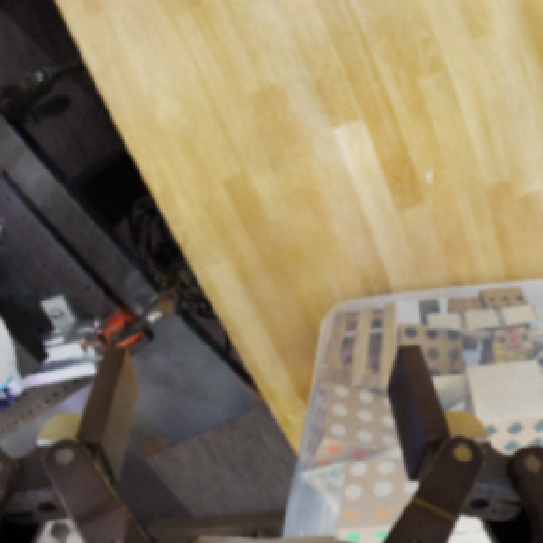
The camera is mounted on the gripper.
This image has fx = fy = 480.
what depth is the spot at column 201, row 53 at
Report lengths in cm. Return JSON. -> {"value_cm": 36.5}
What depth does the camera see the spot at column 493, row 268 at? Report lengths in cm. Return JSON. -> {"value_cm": 42.2}
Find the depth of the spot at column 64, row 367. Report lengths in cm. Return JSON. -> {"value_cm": 48.0}
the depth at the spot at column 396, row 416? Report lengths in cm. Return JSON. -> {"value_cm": 14.2}
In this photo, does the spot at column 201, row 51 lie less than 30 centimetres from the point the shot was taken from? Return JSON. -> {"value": false}
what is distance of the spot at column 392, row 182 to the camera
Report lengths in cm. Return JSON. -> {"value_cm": 39.8}
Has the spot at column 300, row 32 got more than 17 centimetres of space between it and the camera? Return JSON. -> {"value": true}
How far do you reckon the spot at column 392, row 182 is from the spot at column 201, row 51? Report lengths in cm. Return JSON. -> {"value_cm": 19.5}
